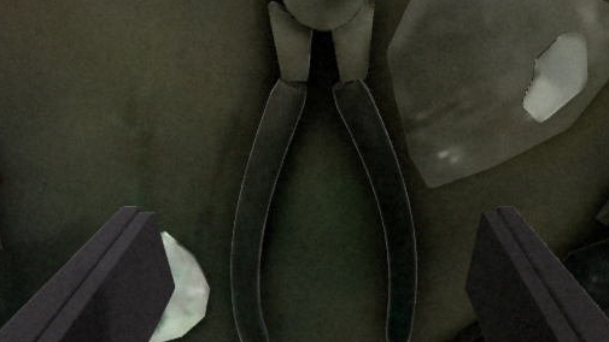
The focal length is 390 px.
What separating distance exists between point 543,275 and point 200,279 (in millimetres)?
149

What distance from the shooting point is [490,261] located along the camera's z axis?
2.95 inches

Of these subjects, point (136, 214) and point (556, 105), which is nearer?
point (136, 214)

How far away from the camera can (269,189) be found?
14.3cm

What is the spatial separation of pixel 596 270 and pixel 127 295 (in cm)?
15.8

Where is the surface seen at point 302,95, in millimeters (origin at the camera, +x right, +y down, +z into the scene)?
(0, -24, 127)

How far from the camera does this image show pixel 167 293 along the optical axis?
9.1 centimetres

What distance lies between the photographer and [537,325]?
0.185 ft

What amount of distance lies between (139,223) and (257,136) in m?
0.06

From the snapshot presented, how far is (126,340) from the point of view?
0.241 ft

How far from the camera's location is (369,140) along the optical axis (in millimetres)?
131

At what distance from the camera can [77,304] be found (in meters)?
0.06

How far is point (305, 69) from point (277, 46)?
11 millimetres

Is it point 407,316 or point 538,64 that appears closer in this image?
point 538,64

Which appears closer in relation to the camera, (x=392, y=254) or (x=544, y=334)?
(x=544, y=334)

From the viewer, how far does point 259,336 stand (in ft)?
0.59

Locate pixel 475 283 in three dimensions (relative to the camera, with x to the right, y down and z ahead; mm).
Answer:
(38, 25, 83)

